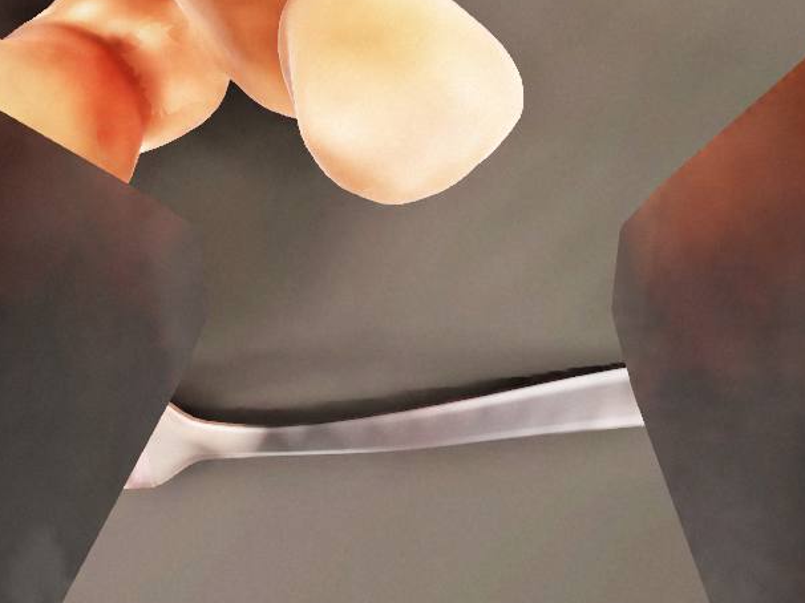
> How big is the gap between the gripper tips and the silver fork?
8.0 cm
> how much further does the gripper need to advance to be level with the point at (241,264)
6.0 cm
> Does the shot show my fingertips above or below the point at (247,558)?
above
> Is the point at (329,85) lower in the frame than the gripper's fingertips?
no
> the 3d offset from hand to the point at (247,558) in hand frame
left by 4.0 cm, down by 10.3 cm, forward by 4.1 cm
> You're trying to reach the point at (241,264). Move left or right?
left
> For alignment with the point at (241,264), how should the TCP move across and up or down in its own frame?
left by 3.8 cm, down by 3.9 cm
